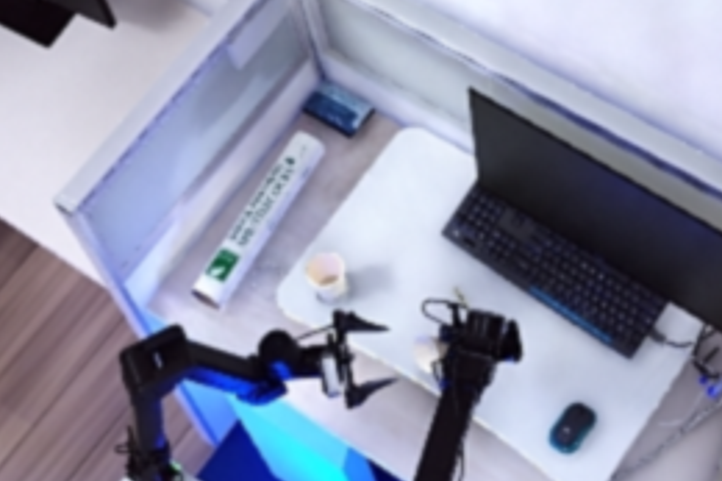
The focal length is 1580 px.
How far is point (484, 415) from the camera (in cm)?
280.3
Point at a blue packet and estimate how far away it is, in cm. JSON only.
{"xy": [337, 107], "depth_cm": 316.2}
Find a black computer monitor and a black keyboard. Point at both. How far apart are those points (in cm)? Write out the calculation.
Black computer monitor: pixel (515, 165), depth ≈ 275.9 cm
Black keyboard: pixel (562, 265), depth ≈ 287.9 cm
Gap in the image plane ≈ 20.3 cm
Depth gap = 287.9 - 275.9 = 12.0 cm
Straight-line distance = sqrt(gap in the image plane^2 + depth gap^2) = sqrt(20.3^2 + 12.0^2) = 23.6 cm
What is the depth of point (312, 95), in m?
3.191
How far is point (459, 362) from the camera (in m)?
2.451
